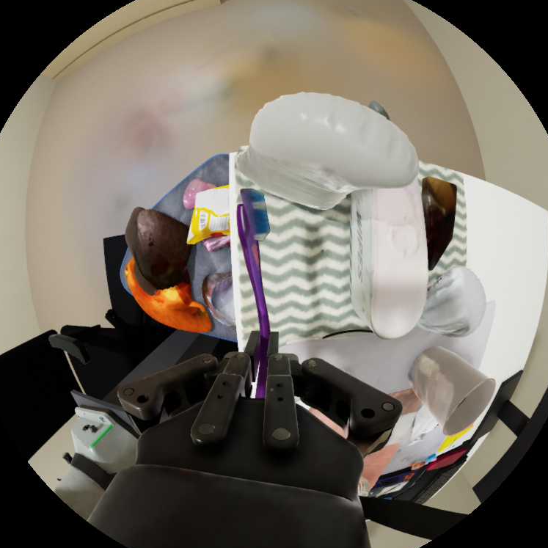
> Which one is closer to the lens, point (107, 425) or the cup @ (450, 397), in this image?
The cup @ (450, 397)
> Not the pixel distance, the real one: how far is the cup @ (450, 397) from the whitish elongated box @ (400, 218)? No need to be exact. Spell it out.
Twenty-one centimetres
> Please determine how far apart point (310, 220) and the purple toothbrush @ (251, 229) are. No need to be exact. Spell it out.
Eleven centimetres
